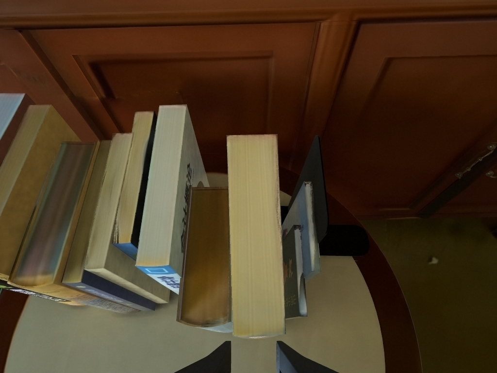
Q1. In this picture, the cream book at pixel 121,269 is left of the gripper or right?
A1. left

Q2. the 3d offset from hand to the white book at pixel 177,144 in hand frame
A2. 0.070m to the left, 0.118m up, 0.135m forward

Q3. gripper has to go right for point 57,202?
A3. nope

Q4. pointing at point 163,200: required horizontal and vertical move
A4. 0.076m to the left, 0.068m up

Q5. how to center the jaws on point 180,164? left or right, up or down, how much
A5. 0.066m to the left, 0.099m up

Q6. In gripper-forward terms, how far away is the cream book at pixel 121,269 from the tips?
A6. approx. 0.121m

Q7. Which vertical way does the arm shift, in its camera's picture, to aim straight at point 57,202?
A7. up

